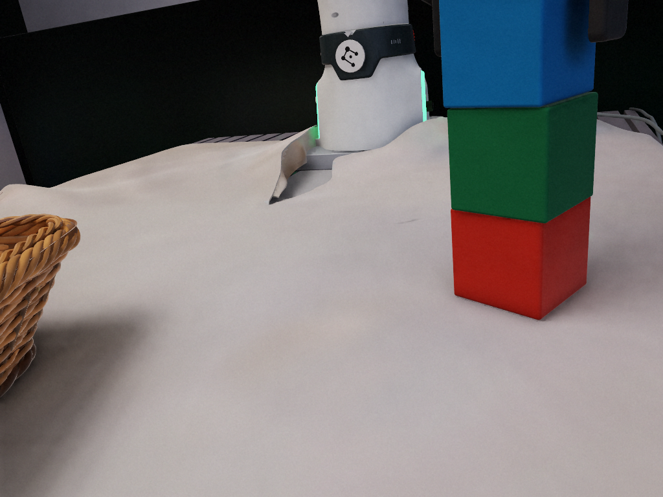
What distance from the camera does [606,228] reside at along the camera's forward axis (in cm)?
35.4

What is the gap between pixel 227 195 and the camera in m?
0.556

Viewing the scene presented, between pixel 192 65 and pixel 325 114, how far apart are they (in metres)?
0.543

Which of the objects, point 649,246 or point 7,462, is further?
point 649,246

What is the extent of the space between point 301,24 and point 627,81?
567 mm

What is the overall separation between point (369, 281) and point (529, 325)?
0.327 ft

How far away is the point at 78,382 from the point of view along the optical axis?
0.250 meters

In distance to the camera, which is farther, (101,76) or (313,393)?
(101,76)

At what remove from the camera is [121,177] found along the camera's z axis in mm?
795

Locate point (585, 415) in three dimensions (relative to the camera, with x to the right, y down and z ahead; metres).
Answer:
(0.090, 0.059, 0.188)

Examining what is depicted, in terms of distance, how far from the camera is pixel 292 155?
0.640 metres

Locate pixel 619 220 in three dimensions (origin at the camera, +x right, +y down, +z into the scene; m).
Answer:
(0.196, -0.019, 0.364)

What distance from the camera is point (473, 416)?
195mm

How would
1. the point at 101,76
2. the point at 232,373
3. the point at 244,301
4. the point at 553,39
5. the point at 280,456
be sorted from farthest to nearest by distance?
the point at 101,76 → the point at 244,301 → the point at 232,373 → the point at 553,39 → the point at 280,456

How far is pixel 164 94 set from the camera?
1.166 metres

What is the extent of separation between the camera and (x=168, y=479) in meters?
0.183

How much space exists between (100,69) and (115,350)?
111.5cm
